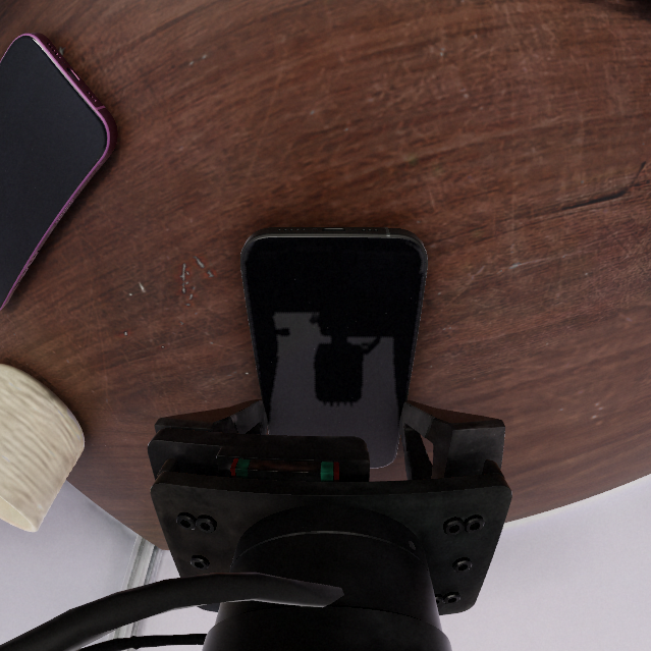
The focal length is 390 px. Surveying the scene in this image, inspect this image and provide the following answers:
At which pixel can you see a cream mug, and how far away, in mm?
(13,466), 177 mm

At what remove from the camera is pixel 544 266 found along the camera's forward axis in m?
0.15

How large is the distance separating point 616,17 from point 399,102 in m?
0.10

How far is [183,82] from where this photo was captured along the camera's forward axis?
0.375 feet

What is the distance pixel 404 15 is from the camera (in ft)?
0.32

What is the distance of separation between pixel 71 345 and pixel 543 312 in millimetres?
255

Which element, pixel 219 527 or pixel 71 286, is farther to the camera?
pixel 71 286

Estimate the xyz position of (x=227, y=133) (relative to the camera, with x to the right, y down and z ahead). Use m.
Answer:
(-0.036, -0.068, 0.126)

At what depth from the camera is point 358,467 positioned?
107 mm

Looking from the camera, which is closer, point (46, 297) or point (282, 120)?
point (282, 120)

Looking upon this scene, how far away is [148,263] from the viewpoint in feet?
0.53

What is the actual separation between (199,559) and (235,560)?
0.83 inches

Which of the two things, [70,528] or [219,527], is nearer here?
[219,527]

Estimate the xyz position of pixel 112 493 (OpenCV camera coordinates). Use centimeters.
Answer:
(-20.6, 16.3, 31.7)

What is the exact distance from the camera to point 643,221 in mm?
130

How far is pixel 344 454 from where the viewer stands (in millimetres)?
108

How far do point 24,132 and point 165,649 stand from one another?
20.44 inches

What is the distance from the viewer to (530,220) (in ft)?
0.45
